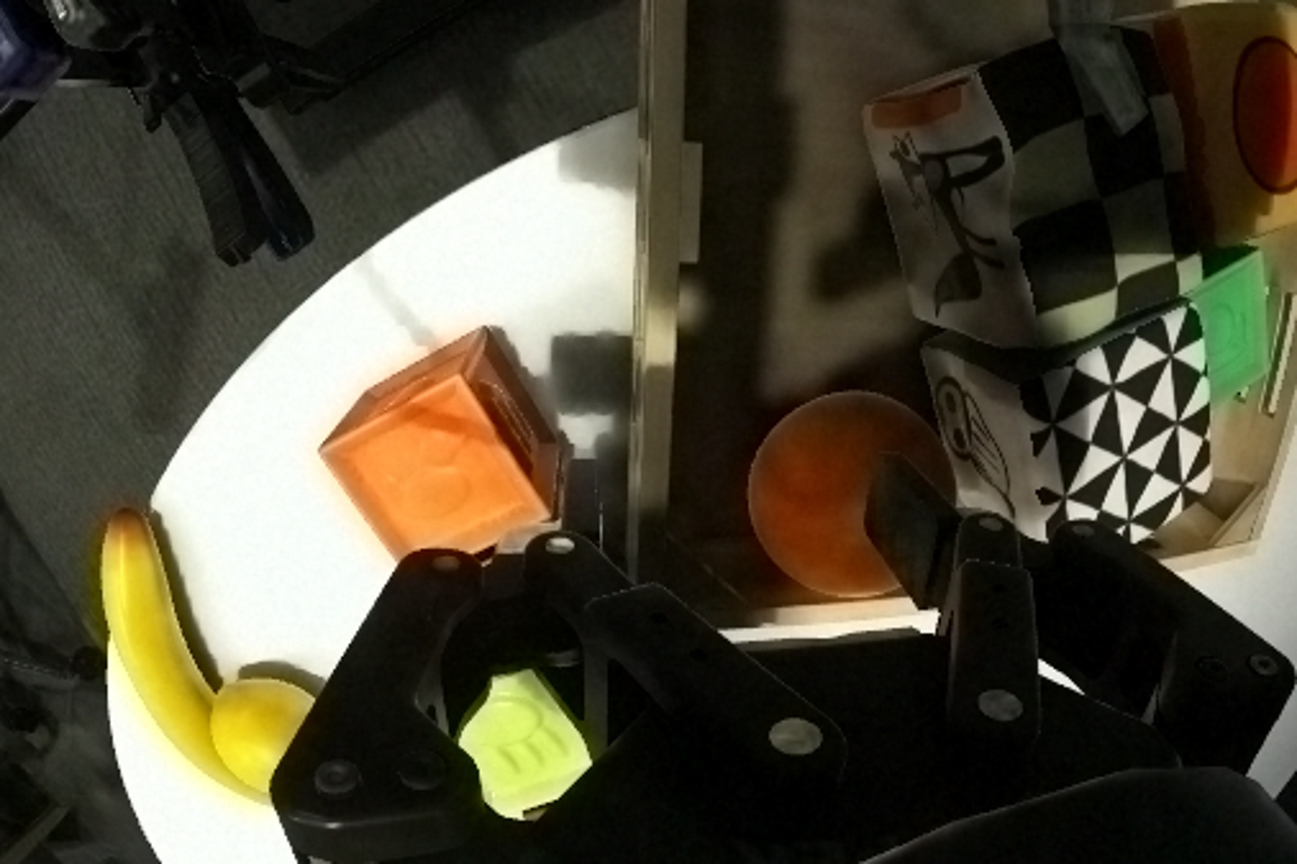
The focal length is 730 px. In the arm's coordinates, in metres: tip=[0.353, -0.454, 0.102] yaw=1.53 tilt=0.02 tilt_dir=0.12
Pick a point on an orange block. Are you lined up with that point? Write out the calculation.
Orange block: pixel (447, 447)
Spot straight below the gripper: (684, 367)
Error right in the picture ≈ -0.077 m
Error up in the picture ≈ -0.010 m
Picture right, in the arm's axes = (cos(yaw), sin(yaw)) = (cos(1.53), sin(1.53)) = (0.041, 0.999)
Picture up, in the arm's axes = (-sin(yaw), cos(yaw)) = (-0.999, 0.041)
Move = error right × picture right + error up × picture up = -0.077 × (0.041, 0.999) + (-0.010) × (-0.999, 0.041) = (0.007, -0.077) m
New position = tip + move = (0.353, -0.454) + (0.007, -0.077) = (0.360, -0.531) m
Distance to move = √(0.007² + (-0.077)²) = 0.077 m
Lined up (within 0.02 m)? 0.077 ≥ 0.02, so no
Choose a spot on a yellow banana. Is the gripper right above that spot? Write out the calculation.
Yellow banana: pixel (132, 614)
Spot straight below the gripper: (684, 367)
Error right in the picture ≈ -0.229 m
Error up in the picture ≈ -0.102 m
Picture right, in the arm's axes = (cos(yaw), sin(yaw)) = (cos(1.53), sin(1.53)) = (0.041, 0.999)
Picture up, in the arm's axes = (-sin(yaw), cos(yaw)) = (-0.999, 0.041)
Move = error right × picture right + error up × picture up = -0.229 × (0.041, 0.999) + (-0.102) × (-0.999, 0.041) = (0.093, -0.233) m
New position = tip + move = (0.353, -0.454) + (0.093, -0.233) = (0.446, -0.687) m
Distance to move = √(0.093² + (-0.233)²) = 0.251 m
Lined up (within 0.02 m)? 0.251 ≥ 0.02, so no
